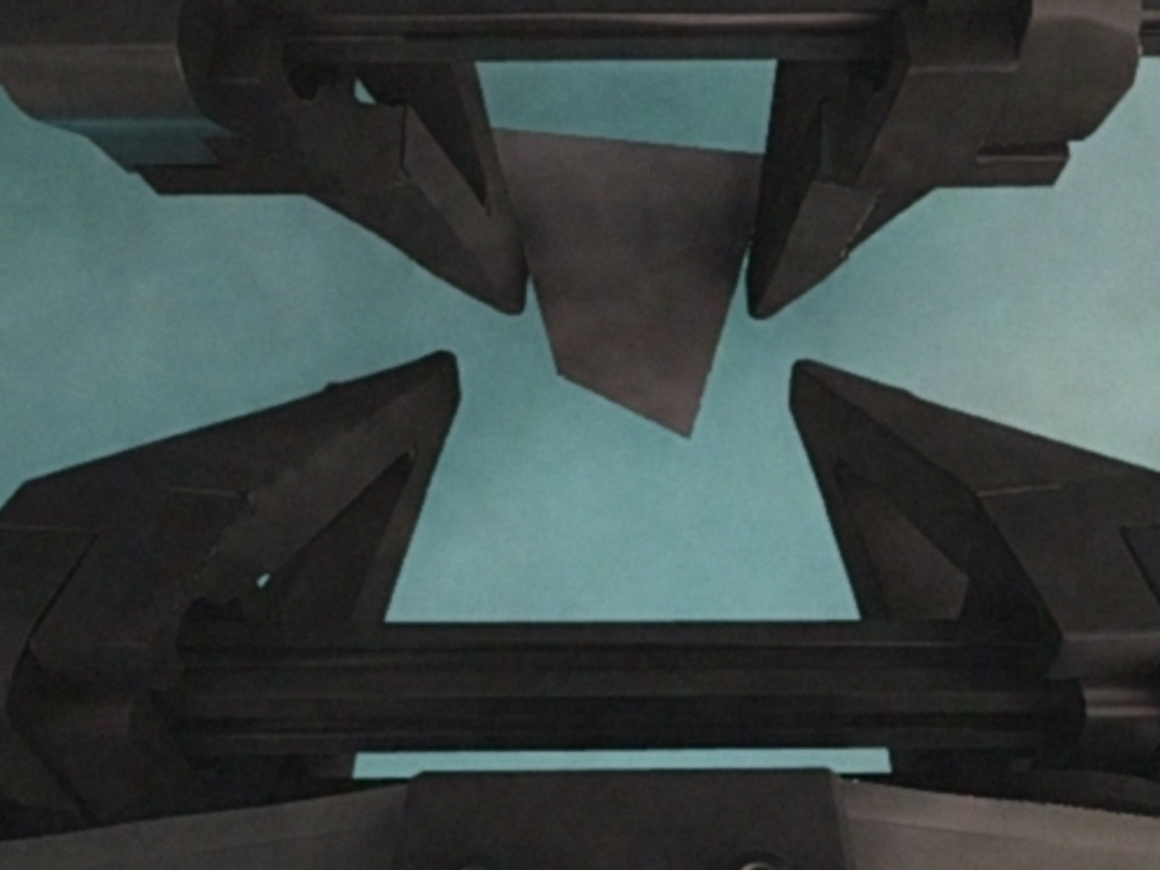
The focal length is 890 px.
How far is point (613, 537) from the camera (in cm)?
24.1
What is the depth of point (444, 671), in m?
0.090
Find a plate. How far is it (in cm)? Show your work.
Position in the image: (606, 244)
Edges: (603, 396), (627, 141)
Size in pixels = √((627 - 603)² + (396 - 141)²) = 256 px
Actual size ≈ 5.1 cm
Distance from the camera = focal length × actual size / size in pixels = 890 × 5.1 / 256 = 17.7 cm
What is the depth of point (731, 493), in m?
0.243
